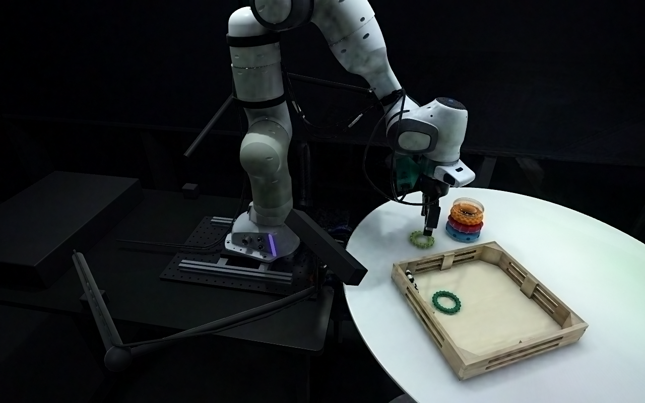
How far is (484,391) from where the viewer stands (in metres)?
0.679

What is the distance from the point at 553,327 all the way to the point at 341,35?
0.769 m

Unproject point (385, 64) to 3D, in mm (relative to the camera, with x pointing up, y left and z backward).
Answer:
(314, -144, -840)

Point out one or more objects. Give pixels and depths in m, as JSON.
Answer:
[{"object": "red toy", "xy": [471, 227], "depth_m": 1.017}, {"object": "blue ring", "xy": [449, 229], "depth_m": 1.058}, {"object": "dark green ring", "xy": [437, 295], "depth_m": 0.856}, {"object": "wooden crate", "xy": [491, 305], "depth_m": 0.850}, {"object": "clear ring", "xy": [457, 207], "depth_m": 1.015}]

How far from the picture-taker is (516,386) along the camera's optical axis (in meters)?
0.689

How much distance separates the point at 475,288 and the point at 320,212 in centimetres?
61.3

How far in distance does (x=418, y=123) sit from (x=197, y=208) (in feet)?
2.935

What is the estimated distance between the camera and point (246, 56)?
2.527ft

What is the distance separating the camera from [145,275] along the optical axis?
106.8 centimetres

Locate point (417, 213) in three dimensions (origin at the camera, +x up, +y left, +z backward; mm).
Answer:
(-39, -302, -1156)

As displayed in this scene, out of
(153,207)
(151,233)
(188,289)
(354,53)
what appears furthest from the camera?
(153,207)

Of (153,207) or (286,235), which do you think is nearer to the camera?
(286,235)

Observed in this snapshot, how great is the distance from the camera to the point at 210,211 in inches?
52.93

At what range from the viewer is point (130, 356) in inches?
21.17

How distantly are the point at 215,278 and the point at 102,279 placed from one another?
33.1 centimetres

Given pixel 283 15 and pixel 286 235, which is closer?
pixel 283 15

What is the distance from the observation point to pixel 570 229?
1110 mm

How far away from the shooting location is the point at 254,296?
1.003 metres
